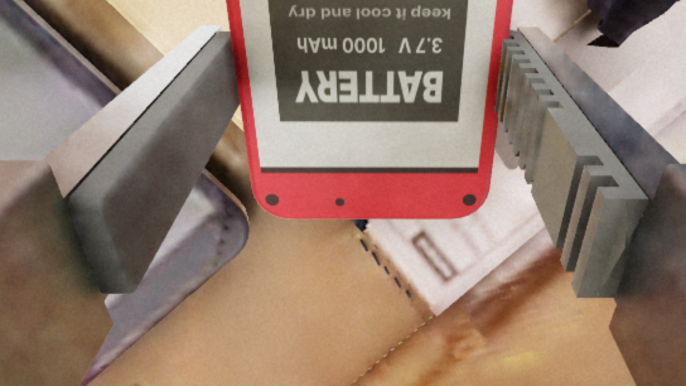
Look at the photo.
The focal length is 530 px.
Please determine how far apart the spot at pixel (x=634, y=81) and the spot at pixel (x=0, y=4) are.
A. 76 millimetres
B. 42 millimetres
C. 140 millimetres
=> C
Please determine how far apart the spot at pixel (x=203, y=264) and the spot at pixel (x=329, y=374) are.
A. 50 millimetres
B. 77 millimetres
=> A
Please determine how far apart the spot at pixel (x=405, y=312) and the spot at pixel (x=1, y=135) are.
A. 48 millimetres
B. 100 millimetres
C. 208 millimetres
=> B
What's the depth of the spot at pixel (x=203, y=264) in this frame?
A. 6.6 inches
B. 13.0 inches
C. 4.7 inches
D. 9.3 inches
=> C
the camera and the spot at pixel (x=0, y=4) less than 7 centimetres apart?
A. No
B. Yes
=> A
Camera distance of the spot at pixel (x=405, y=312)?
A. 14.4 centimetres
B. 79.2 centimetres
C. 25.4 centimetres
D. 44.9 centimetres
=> A
